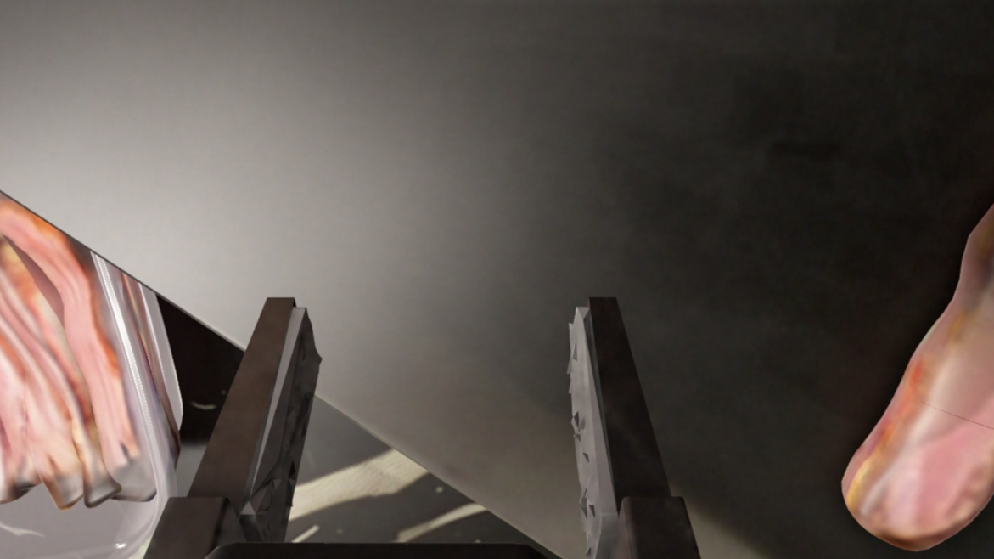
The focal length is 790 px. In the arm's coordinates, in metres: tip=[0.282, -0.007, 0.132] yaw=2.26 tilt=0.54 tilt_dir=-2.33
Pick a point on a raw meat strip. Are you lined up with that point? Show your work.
Raw meat strip: pixel (906, 499)
Where the gripper would land: (484, 249)
Offset right in the image ≈ 0.113 m
Offset up in the image ≈ -0.062 m
Image right, in the arm's axes = (cos(yaw), sin(yaw)) = (cos(2.26), sin(2.26)) = (-0.636, 0.772)
Image up, in the arm's axes = (-sin(yaw), cos(yaw)) = (-0.772, -0.636)
Move = offset right · image right + offset up · image up = 0.113 · (-0.636, 0.772) + (-0.062) · (-0.772, -0.636) = (-0.024, 0.127) m
New position = tip + move = (0.282, -0.007) + (-0.024, 0.127) = (0.258, 0.120) m
Length of the move = √((-0.024)² + 0.127²) = 0.129 m
Lined up (within 0.02 m)? 0.129 ≥ 0.02, so no
